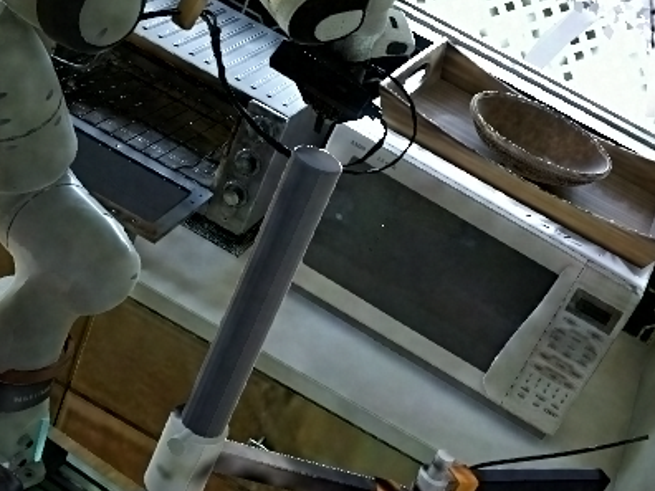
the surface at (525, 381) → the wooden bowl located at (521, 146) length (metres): 0.4
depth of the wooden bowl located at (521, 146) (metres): 1.8
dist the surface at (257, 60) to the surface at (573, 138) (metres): 0.5
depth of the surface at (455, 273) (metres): 1.7
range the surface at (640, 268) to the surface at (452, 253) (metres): 0.3
